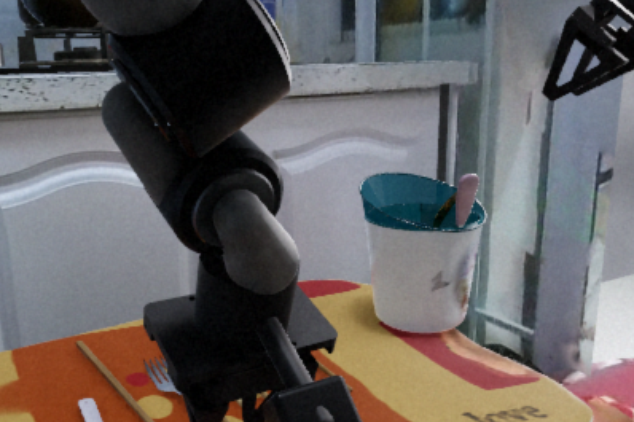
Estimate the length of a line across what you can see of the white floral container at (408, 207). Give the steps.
Actual size ≈ 10.4 cm
Edge pixels: (368, 252), (476, 252)
Size in pixels = 476 - 368 = 108 px
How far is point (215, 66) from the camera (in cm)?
25.5
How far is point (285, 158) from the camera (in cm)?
104.4
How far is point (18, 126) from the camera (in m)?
0.85
